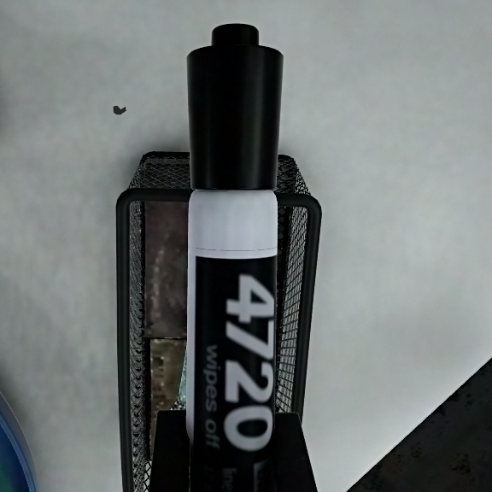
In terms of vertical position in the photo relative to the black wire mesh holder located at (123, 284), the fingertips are further down.
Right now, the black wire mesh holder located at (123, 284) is 0.062 meters from the gripper tips.
